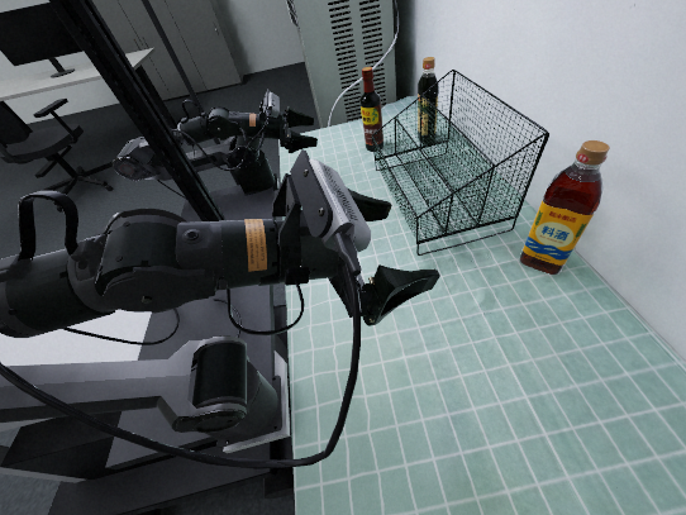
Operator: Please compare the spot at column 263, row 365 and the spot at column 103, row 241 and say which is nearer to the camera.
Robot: Looking at the spot at column 263, row 365 and the spot at column 103, row 241, what sits nearer the lens is the spot at column 103, row 241.
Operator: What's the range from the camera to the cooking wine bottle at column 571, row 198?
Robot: The photo places the cooking wine bottle at column 571, row 198 at a depth of 17.3 inches.
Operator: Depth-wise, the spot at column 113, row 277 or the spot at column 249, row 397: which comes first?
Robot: Of the spot at column 113, row 277 and the spot at column 249, row 397, the shallower in depth is the spot at column 113, row 277.
